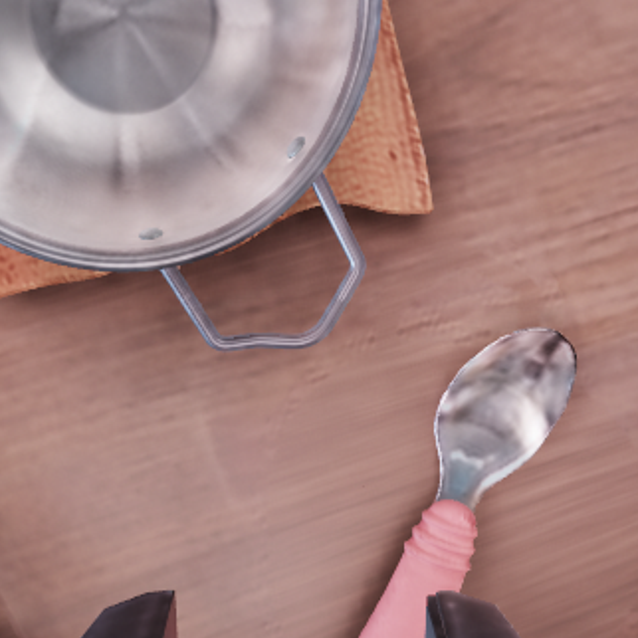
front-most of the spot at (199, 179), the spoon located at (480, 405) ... the spot at (199, 179)
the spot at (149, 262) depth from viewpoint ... 164 mm
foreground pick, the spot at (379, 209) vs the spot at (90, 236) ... the spot at (90, 236)
